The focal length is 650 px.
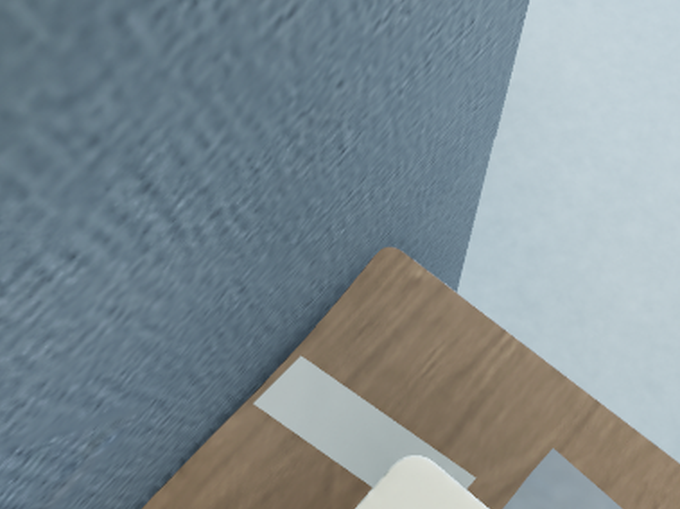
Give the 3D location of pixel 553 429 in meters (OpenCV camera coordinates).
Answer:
(0.091, 0.075, 0.266)

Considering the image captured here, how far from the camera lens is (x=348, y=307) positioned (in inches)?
11.66

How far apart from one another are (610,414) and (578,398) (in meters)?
0.015

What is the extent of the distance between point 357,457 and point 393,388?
0.109 ft

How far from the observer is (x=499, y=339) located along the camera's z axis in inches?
11.18

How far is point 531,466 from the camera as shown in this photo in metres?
0.261

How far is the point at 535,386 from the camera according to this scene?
0.274 metres

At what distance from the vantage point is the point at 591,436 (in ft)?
0.865

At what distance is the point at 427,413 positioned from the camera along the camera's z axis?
0.274 meters

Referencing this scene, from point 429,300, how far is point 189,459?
124 millimetres

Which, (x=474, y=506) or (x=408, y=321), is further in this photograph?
(x=408, y=321)

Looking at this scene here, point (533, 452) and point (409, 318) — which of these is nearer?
point (533, 452)

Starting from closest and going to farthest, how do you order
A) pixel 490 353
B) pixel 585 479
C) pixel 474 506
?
pixel 474 506 < pixel 585 479 < pixel 490 353

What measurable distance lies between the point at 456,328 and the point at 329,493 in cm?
9.0

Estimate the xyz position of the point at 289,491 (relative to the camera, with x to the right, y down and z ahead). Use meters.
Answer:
(-0.021, 0.099, 0.266)

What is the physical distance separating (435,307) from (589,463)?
9.4 cm

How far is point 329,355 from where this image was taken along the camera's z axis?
0.945ft

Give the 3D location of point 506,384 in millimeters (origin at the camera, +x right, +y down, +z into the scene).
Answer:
(73, 57, 276)

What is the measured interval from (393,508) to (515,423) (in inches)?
4.70

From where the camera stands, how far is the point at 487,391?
0.903 feet

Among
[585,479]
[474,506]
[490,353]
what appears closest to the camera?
[474,506]

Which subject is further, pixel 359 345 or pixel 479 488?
pixel 359 345

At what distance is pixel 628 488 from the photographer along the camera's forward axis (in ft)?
0.833
